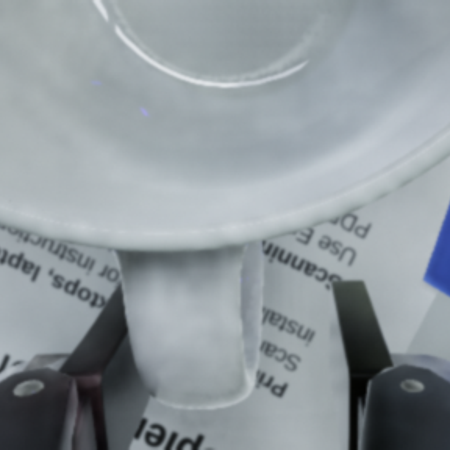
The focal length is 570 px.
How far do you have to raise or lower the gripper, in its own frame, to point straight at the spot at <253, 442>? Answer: You need 5.5 cm down.
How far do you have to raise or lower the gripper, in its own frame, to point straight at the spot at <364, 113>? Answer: You need 4.4 cm up.
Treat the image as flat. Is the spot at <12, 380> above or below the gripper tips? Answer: The spot at <12, 380> appears below the gripper tips in the image.
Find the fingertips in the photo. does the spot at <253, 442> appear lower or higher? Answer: In the photo, the spot at <253, 442> appears lower than the fingertips.
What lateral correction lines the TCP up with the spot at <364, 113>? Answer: My estimate is 2.7 cm right.
